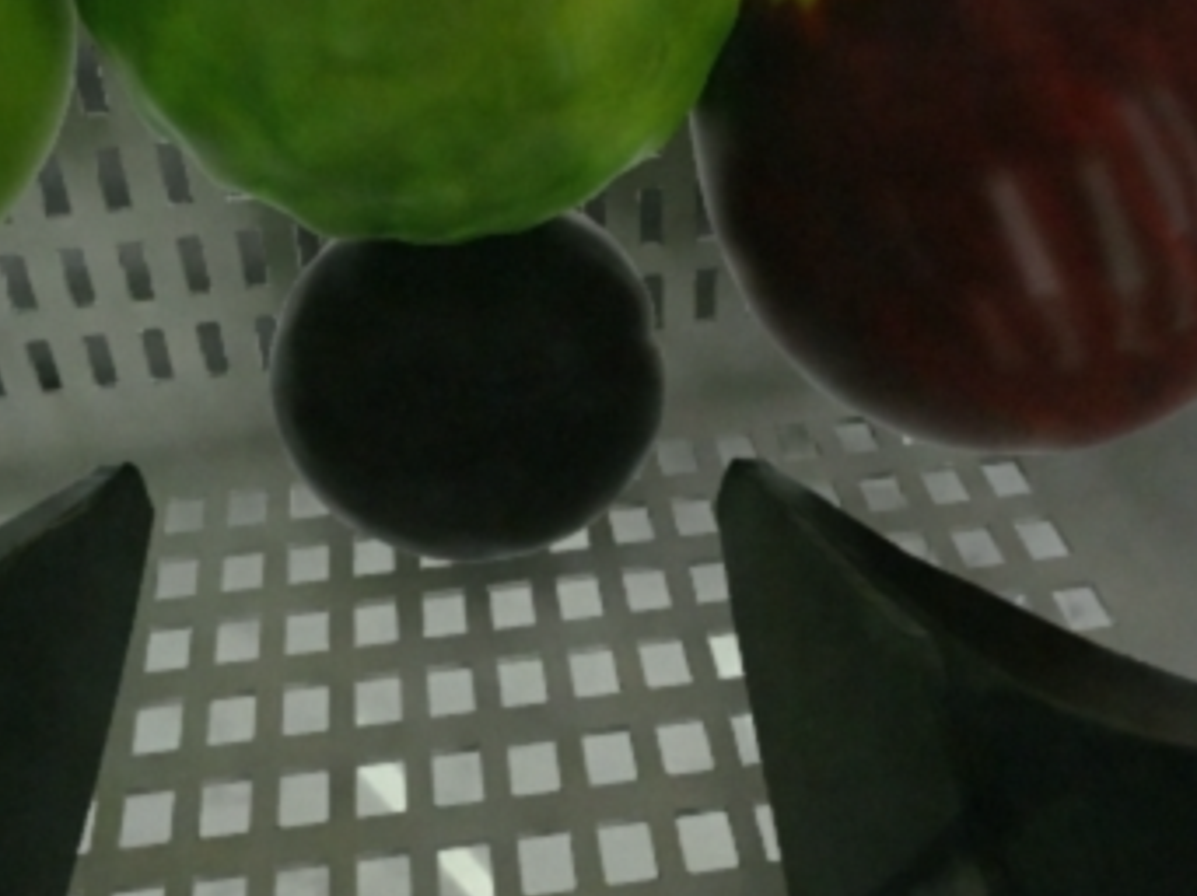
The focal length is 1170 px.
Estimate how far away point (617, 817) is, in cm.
15.3
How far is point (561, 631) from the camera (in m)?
0.17
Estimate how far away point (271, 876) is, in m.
0.15
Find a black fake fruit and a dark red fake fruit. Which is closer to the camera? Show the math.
Black fake fruit: at (467, 386), depth ≈ 15.0 cm
Dark red fake fruit: at (1069, 92), depth ≈ 11.8 cm
Depths: 11.8 < 15.0
Closer to the camera: dark red fake fruit
